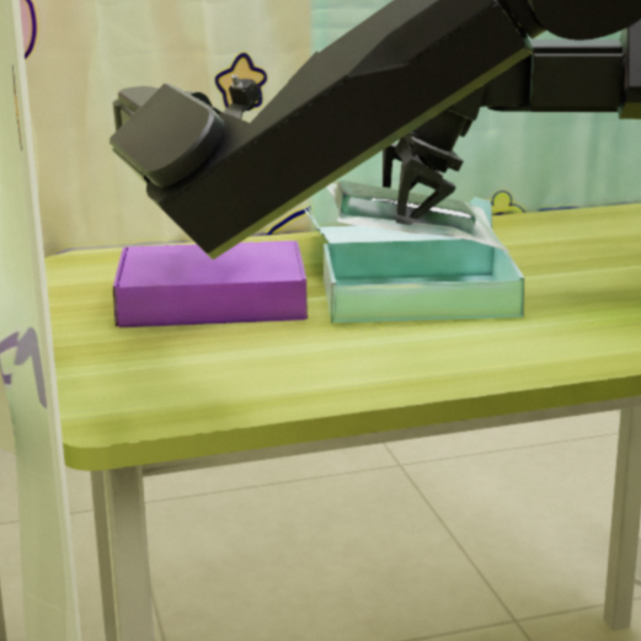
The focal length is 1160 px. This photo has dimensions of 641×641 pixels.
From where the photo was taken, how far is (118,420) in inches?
43.85

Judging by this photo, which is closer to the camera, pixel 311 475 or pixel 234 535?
pixel 234 535

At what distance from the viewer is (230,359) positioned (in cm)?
125.0

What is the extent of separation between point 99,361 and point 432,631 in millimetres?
1009

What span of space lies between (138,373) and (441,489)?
54.09 inches

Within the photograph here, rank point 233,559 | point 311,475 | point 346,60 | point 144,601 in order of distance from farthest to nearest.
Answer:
point 311,475 → point 233,559 → point 144,601 → point 346,60

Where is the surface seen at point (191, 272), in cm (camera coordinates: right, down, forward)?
(-15.3, -5.7, 137.2)

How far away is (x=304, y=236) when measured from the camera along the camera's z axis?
1676mm

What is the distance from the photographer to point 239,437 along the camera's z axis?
109.9 centimetres

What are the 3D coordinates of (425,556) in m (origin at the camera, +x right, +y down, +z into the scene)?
(0.201, 0.454, 2.237)

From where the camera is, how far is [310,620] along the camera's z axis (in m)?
2.05

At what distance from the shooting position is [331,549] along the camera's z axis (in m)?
2.26

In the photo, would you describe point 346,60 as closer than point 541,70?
Yes

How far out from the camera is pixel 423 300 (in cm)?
134.3

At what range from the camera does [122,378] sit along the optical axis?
1.21 meters

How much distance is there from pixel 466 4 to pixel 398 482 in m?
1.73

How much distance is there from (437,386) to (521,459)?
58.33 inches
